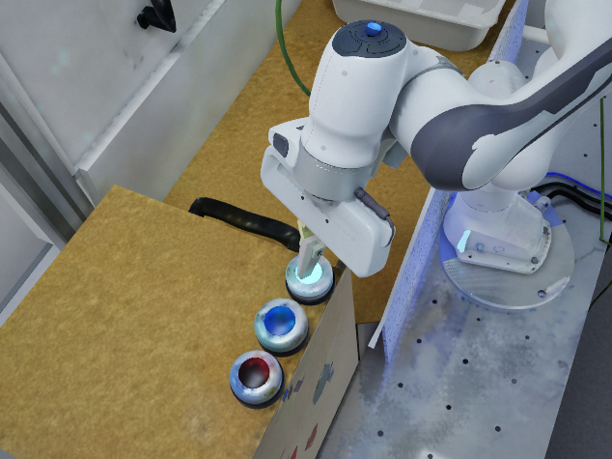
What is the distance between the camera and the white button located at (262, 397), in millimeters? 764 mm.
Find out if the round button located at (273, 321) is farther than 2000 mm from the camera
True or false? False.
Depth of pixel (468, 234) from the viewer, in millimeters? 1266 mm.
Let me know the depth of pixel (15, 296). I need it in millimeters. 1407 mm.
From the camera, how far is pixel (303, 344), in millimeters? 818 mm.
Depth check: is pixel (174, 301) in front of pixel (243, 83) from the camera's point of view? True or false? True.
